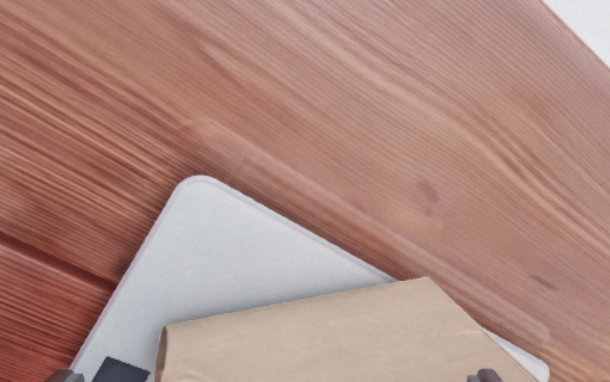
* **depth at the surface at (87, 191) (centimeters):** 23.7
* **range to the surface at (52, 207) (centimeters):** 23.6
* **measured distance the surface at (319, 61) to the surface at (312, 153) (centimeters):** 4.7
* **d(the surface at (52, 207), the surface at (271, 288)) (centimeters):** 11.3
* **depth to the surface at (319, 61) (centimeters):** 24.3
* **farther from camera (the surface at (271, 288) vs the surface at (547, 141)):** surface at (547, 141)
